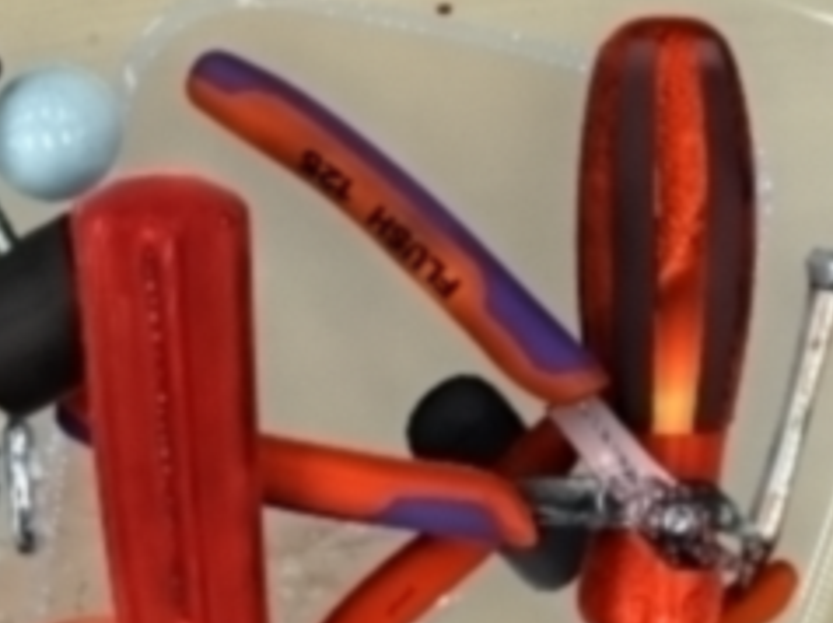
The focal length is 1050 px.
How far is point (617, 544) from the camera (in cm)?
17.8
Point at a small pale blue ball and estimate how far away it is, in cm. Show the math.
Position in the image: (36, 131)
Edge pixels: (54, 63), (54, 203)
Apparent size = 203 - 63 = 140 px
Physical size ~ 2.4 cm
Distance = focal length * physical size / apparent size = 1050 * 2.4 / 140 = 18.0 cm
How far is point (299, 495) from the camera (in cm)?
17.8
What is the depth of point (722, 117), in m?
0.160
